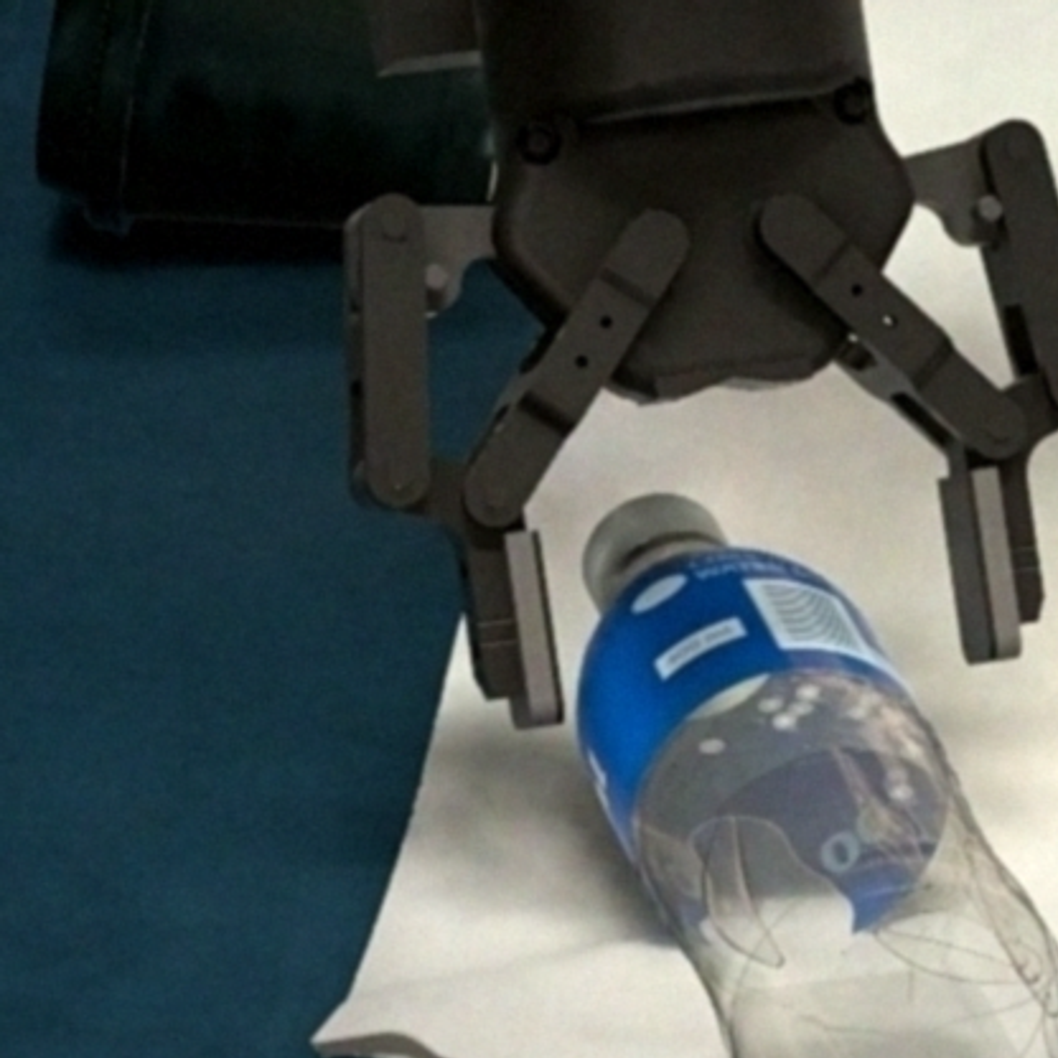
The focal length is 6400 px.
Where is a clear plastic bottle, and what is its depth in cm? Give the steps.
Pixel: (705, 787)
Edge pixels: (674, 935), (946, 752)
Size in the image = √((946 − 674)² + (935 − 752)²) = 328 px
True size ≈ 6.4 cm
Distance = focal length × true size ÷ size in the image = 6400 × 6.4 ÷ 328 = 124.9 cm
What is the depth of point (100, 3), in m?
1.479
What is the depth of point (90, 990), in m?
1.243
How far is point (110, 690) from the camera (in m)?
1.344
